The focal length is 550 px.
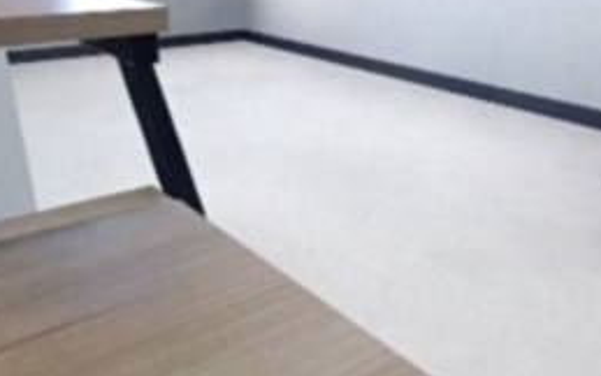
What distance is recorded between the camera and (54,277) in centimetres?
30.2

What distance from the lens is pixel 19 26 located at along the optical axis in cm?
30.1

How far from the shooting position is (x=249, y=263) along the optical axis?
1.078ft

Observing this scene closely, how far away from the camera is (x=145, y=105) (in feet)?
1.39

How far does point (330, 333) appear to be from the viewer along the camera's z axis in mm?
272

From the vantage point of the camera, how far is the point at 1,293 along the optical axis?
0.931 ft

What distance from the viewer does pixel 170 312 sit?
279 mm

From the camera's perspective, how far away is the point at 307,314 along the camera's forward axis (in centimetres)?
28.5

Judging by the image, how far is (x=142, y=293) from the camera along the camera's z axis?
29.2 centimetres

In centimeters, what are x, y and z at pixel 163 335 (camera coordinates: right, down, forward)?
(-6.9, 7.3, 26.1)
